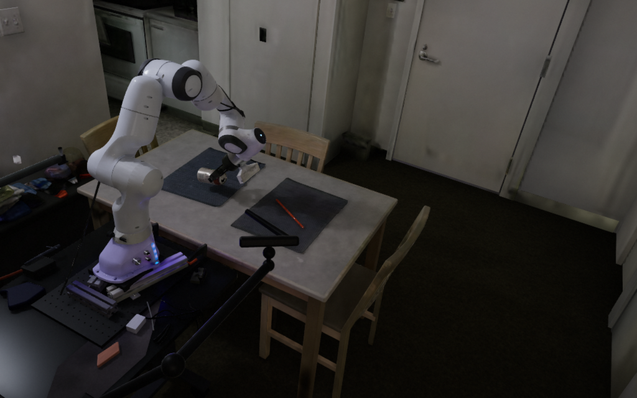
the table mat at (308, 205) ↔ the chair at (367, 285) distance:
0.45 meters
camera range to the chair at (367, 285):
2.15 meters
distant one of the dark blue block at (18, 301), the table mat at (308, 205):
the table mat
